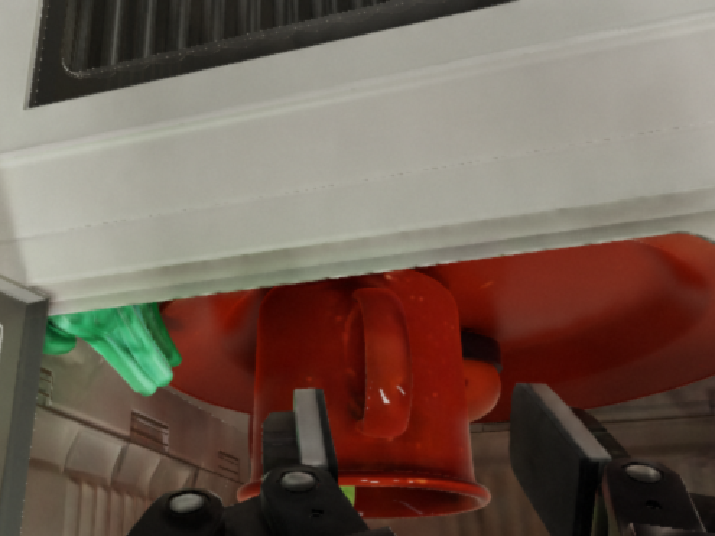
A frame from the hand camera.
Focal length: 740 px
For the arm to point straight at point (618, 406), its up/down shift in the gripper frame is 0.100 metres down.
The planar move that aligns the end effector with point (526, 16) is 0.033 metres to the right and 0.092 metres up.
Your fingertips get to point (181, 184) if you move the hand 0.055 metres to the left, 0.050 metres up and 0.045 metres forward.
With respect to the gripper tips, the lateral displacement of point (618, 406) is 0.168 metres to the right.
